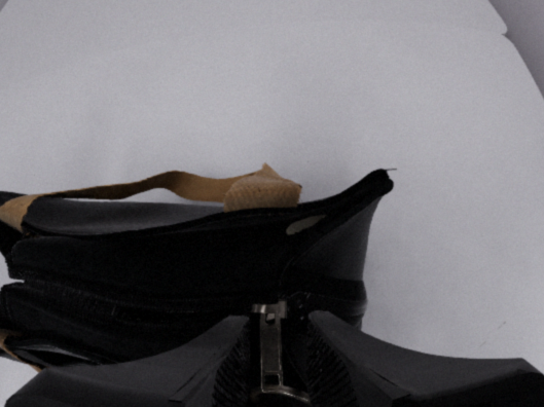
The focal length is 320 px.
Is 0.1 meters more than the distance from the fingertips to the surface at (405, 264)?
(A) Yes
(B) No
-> (B) No
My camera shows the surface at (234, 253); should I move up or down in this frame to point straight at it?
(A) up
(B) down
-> (A) up
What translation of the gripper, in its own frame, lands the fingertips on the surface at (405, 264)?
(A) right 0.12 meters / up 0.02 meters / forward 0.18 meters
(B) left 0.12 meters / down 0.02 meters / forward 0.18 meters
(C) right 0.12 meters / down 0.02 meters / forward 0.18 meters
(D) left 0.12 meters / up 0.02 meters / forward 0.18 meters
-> (C) right 0.12 meters / down 0.02 meters / forward 0.18 meters
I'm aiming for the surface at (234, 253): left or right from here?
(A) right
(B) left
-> (B) left
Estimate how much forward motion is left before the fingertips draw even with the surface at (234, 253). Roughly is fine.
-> 0.03 meters.
